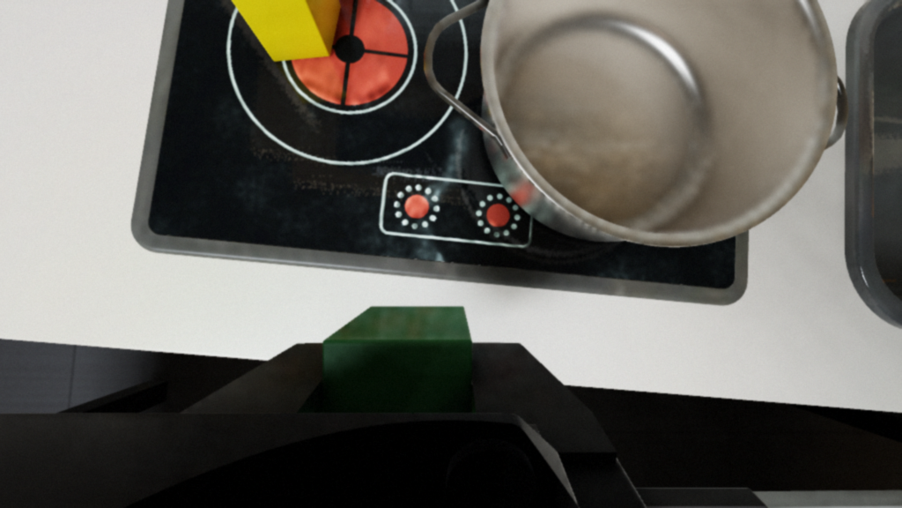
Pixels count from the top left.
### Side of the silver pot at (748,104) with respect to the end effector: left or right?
Right

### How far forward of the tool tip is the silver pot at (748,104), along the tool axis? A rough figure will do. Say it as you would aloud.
Eight centimetres

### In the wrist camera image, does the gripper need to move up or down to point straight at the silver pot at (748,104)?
Up

